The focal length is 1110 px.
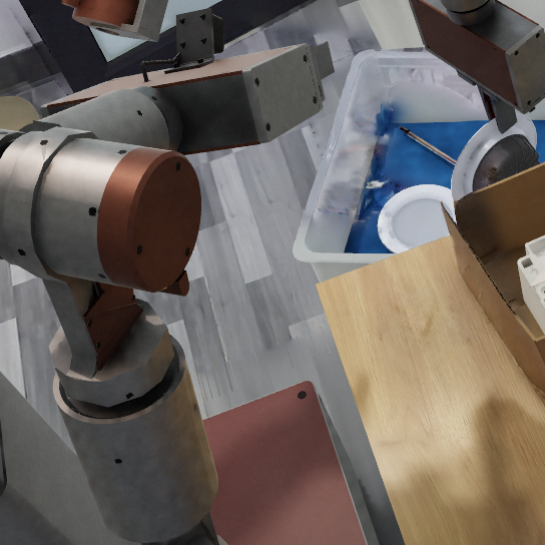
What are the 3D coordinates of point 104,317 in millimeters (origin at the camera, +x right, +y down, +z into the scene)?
(-84, 22, 569)

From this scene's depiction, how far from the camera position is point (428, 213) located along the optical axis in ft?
4.92

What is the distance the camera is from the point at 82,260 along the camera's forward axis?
0.50 metres

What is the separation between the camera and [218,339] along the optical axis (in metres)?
2.00

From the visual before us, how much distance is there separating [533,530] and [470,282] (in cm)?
21.6

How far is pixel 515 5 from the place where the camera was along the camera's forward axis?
1812 mm

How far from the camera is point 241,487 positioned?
4.870 feet

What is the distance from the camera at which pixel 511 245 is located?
3.228ft

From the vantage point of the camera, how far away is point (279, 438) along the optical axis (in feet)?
4.96

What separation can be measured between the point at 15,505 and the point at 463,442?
36.3cm

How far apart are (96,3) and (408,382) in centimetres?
47.1

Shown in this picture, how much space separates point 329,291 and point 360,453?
831 millimetres

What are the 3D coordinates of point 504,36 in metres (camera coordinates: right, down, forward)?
(0.213, -0.217, 1.002)

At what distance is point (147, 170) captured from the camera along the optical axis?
490 mm

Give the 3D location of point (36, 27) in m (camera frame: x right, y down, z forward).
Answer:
(-0.464, -0.483, 2.194)

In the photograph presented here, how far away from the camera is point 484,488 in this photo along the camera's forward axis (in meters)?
0.88

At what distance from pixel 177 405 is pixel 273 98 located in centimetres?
18.4
